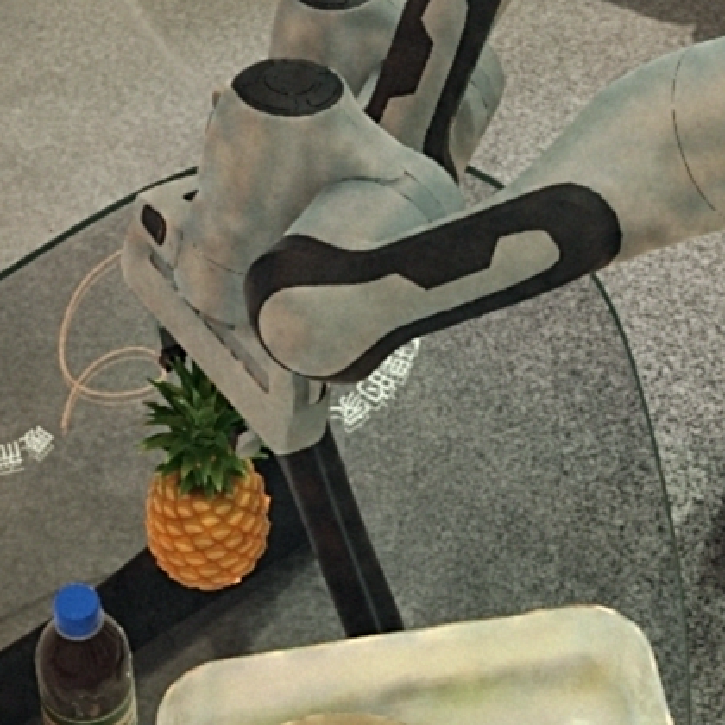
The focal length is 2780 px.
Is the spot at column 176, row 130 farther from the camera than the pineapple at column 221, row 527? Return JSON.

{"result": true}

which of the spot at column 415, row 318 and the spot at column 287, row 9 does the camera see from farther away
Return JSON.

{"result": "spot at column 287, row 9"}

Which of the spot at column 510, row 83 and the spot at column 161, row 256 is at the greater distance from the camera? Return JSON.

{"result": "spot at column 510, row 83"}

Does the spot at column 461, row 104 appear deeper in the image than the spot at column 354, row 380? Return JSON.

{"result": true}

The dark bottle at column 102, row 677 is how far from the camera in m? Return JSON.

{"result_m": 1.85}

What is the direct line distance between the spot at column 461, row 104 and the pineapple at column 221, row 527 in m? Return JSON.

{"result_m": 0.36}

